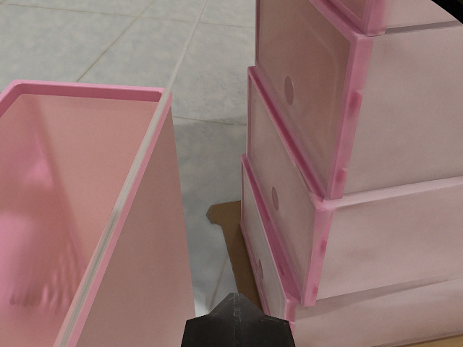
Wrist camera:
Input: side-to-side offset of the pink box seen at (395, 238) from fingertips
Output: right 0.122 meters
Input: how far left right up down to get on the spot at pixel (270, 93)
Output: right 0.034 meters / up 0.077 meters
Input: how far away is the pink box seen at (395, 238) from the camera in this shot
Output: around 0.340 meters
Input: For pointing straight at the spot at pixel (365, 84), is the needed shift up or down in the camera frame?
Output: up
Input: From the tips of the fingers, how far is it to the spot at pixel (275, 213)?
Output: around 0.305 meters
Input: How far do the fingertips need to slide left or right to match up with the spot at pixel (365, 84)?
Output: right 0.072 meters
